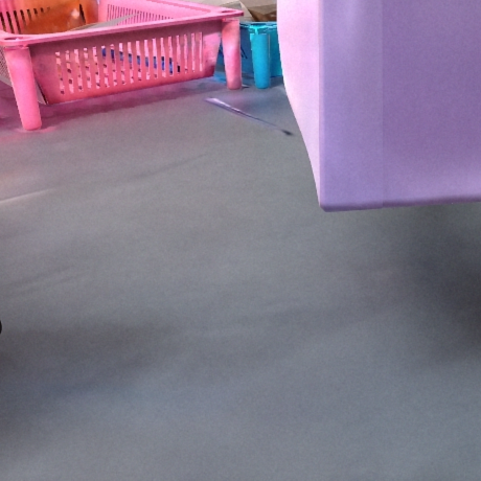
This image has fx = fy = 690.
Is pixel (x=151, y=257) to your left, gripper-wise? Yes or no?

yes

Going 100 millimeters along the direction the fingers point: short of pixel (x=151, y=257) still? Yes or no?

yes

